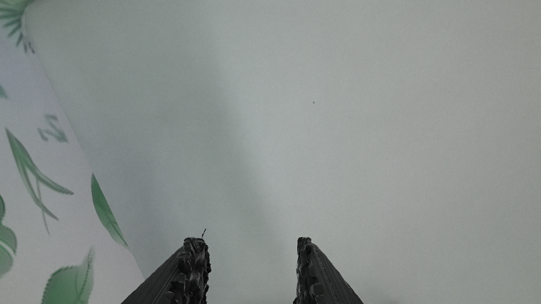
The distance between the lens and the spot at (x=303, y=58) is 0.350 meters.
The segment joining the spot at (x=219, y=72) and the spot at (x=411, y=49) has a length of 0.181 meters.
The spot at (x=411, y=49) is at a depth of 0.339 meters.
